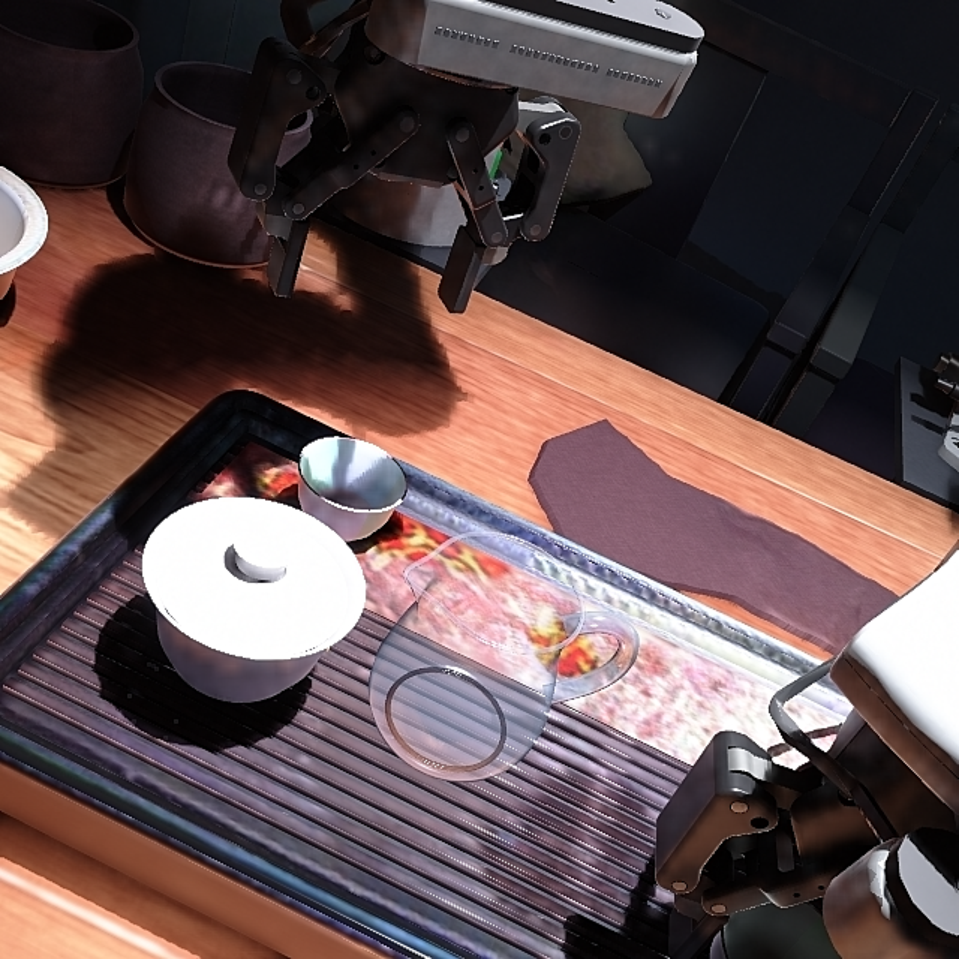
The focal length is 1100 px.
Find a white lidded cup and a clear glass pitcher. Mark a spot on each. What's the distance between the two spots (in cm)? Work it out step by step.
White lidded cup: pixel (221, 676), depth ≈ 42.7 cm
Clear glass pitcher: pixel (486, 676), depth ≈ 42.9 cm
Difference in the image plane ≈ 10.3 cm
Depth difference = 42.9 - 42.7 = 0.2 cm
Straight-line distance = sqrt(difference in the image plane^2 + depth difference^2) = sqrt(10.3^2 + 0.2^2) = 10.3 cm
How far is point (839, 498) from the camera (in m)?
0.845
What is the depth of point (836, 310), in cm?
123.7
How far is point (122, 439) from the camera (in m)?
0.634
